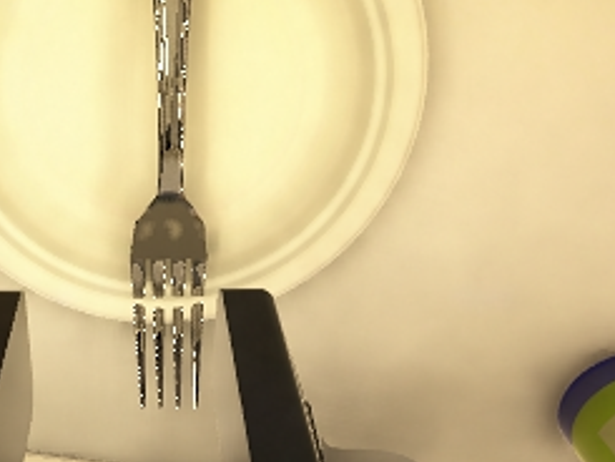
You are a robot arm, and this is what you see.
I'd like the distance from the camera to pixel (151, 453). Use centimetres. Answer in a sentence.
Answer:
It's 28.7 centimeters away.
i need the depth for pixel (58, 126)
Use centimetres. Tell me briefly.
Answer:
21.8 centimeters.
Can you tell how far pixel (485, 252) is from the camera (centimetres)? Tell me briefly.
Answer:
Roughly 27.5 centimeters from the viewpoint.
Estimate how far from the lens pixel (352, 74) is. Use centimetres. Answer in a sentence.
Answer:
The depth is 22.9 centimeters.
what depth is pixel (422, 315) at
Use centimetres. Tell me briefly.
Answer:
Around 28.2 centimeters.
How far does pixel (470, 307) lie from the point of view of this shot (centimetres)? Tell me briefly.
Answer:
Roughly 28.5 centimeters.
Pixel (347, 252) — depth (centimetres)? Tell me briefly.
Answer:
Looks like 26.4 centimeters.
